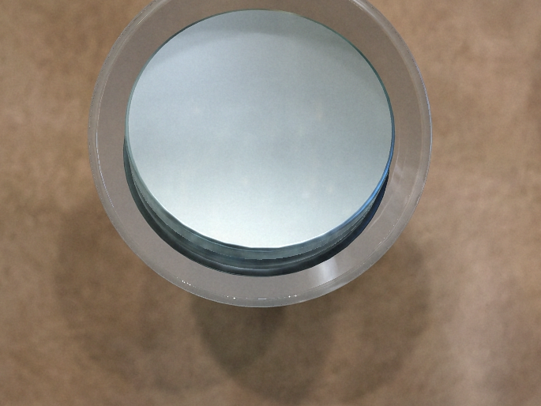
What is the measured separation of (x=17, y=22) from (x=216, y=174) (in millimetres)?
81

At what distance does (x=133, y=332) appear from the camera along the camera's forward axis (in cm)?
19.7

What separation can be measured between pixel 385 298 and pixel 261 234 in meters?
0.080

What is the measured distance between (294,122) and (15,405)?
110 mm

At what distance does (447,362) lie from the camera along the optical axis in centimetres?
20.2

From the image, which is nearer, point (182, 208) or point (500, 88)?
point (182, 208)

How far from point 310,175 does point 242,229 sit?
0.53 inches

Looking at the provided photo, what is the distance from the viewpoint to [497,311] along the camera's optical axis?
20.0 centimetres

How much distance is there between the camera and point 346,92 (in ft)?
0.443

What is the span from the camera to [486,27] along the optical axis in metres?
0.187

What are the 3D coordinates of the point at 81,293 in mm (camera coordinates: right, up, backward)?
(-43, -21, -195)

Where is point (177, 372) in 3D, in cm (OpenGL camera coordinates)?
(-2.2, -3.9, -19.9)

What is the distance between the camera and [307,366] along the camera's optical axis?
0.200 meters

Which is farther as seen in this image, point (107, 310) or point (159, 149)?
point (107, 310)

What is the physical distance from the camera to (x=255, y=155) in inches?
5.11

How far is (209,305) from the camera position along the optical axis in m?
0.197
